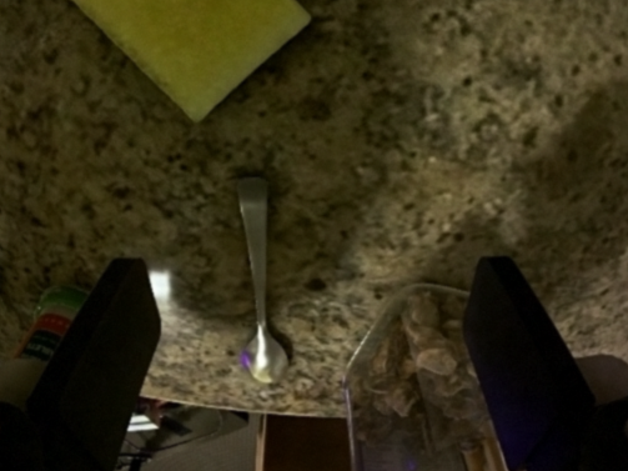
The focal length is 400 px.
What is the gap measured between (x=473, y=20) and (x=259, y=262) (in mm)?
177

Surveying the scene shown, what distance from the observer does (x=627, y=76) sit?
0.582ft

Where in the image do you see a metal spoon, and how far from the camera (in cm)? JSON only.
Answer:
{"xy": [269, 364], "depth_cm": 26.5}

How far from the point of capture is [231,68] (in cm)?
15.8

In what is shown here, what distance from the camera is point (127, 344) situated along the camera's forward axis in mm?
66

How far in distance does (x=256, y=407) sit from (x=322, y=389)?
0.203ft

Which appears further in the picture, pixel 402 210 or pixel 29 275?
pixel 29 275

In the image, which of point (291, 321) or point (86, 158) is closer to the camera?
point (86, 158)

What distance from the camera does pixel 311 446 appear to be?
1.098m

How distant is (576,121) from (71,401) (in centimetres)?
25.4

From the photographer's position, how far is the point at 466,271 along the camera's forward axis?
0.812ft

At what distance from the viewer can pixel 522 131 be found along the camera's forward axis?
0.649 feet

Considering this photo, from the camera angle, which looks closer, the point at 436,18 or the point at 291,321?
the point at 436,18

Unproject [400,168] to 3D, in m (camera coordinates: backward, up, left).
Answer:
(-0.209, 0.036, -0.046)

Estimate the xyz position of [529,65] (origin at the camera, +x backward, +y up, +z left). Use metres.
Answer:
(-0.178, 0.088, -0.114)

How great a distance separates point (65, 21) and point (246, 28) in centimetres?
10.3

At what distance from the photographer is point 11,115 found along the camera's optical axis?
0.597 ft

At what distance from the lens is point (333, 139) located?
200 mm
